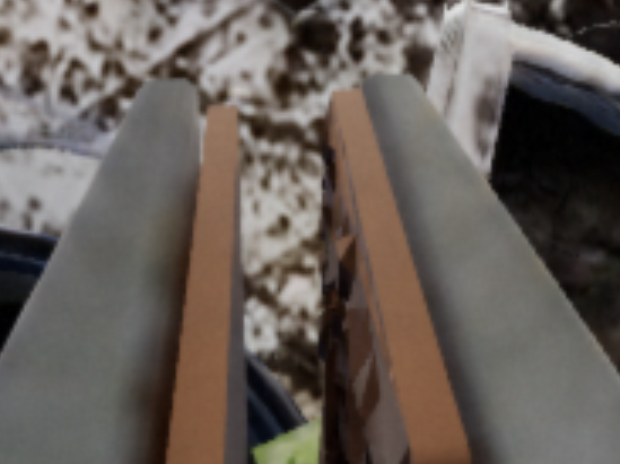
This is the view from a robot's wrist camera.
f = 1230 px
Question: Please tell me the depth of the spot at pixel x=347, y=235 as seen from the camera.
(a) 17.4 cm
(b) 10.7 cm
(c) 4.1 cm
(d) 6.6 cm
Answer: (d)

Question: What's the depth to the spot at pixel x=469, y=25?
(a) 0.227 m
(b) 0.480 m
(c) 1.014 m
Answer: (a)

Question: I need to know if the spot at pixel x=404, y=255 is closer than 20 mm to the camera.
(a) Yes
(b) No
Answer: (b)

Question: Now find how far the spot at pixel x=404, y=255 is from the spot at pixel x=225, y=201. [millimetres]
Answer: 13 mm.

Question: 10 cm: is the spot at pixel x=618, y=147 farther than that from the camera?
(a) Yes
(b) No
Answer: (a)

